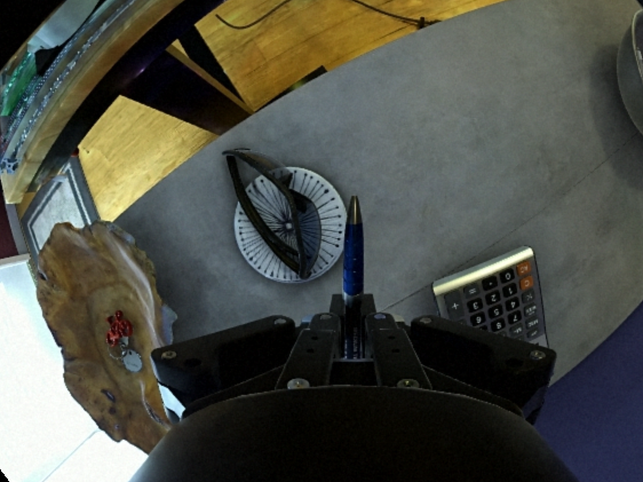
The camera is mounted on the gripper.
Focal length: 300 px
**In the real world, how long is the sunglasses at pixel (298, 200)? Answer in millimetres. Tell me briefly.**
Roughly 115 mm at its longest.

